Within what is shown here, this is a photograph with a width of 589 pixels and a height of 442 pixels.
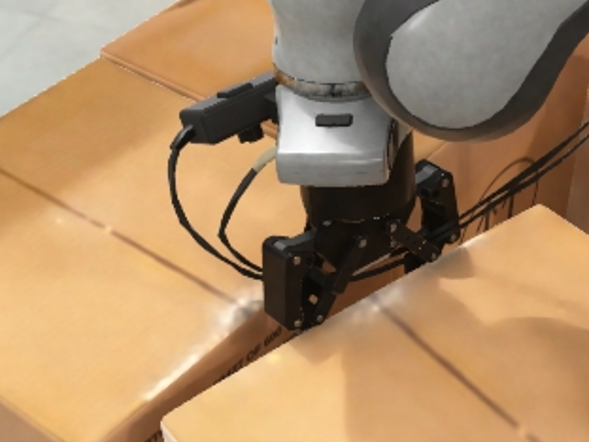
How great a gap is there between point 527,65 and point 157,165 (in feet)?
1.488

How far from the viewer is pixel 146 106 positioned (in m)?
1.049

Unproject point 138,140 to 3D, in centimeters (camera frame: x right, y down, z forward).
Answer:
(-12.8, -6.6, 101.1)

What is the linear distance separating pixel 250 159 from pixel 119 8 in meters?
0.876

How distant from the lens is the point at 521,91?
598mm

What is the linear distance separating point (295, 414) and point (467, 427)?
10.4 cm

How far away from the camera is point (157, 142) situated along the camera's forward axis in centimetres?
100.9

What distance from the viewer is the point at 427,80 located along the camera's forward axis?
596 mm

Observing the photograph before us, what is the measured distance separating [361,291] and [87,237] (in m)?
0.216

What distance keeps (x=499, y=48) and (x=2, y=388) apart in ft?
1.340

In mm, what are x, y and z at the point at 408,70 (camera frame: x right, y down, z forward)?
(55, -72, 598)

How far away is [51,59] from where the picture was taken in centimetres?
169.6

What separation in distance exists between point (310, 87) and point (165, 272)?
0.226 m

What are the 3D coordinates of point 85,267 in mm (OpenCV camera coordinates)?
(-152, 34, 893)

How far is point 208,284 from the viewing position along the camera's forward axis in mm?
877

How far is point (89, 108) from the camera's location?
1.049 m

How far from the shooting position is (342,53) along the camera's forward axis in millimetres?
707

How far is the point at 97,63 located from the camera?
43.43 inches
